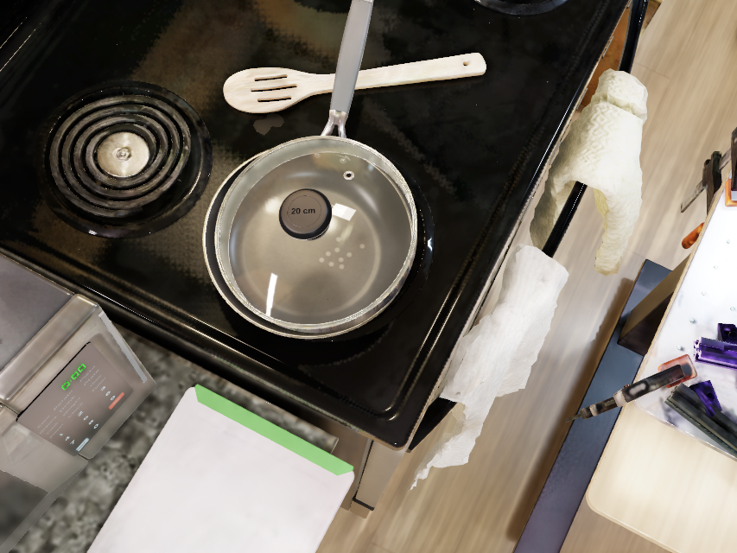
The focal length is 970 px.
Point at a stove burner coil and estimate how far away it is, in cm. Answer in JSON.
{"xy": [132, 155], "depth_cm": 103.5}
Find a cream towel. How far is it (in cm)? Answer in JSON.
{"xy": [605, 130], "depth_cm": 119.3}
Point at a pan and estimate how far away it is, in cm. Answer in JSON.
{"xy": [345, 79], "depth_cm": 101.2}
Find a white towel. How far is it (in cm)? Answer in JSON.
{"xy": [477, 358], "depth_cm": 107.7}
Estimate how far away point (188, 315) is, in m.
1.000
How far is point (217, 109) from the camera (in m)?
1.079
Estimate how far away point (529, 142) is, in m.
1.110
